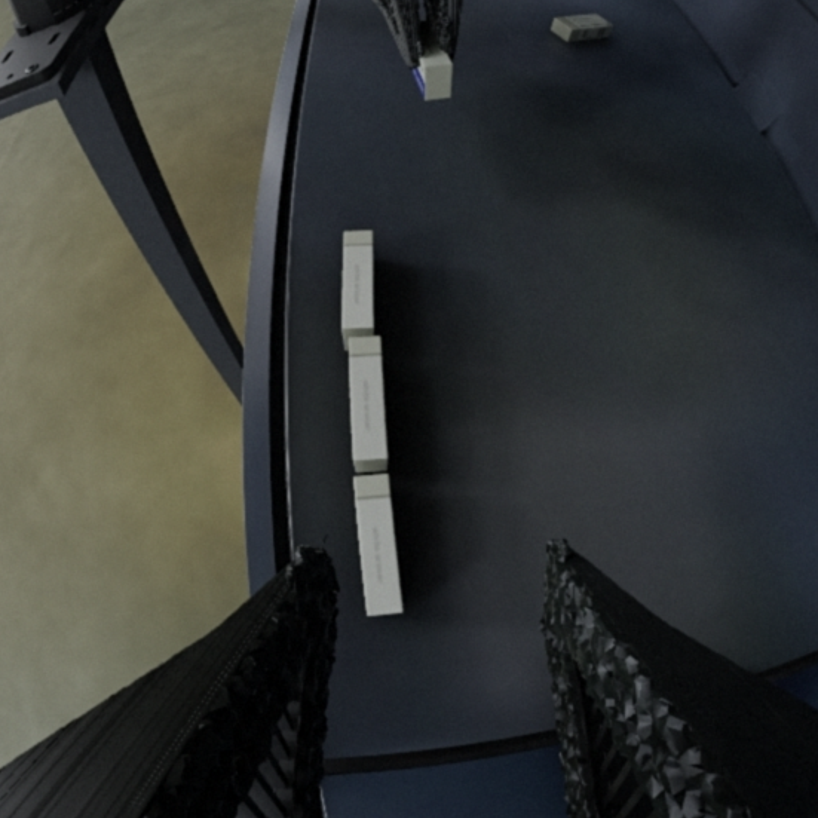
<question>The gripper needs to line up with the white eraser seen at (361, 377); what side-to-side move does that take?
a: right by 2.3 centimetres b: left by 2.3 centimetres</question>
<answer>b</answer>
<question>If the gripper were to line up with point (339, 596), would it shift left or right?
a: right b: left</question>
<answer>b</answer>
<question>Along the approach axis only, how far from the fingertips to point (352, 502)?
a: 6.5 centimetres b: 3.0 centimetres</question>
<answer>a</answer>
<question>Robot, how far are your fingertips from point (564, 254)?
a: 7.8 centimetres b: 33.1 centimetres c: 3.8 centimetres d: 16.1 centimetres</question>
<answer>d</answer>
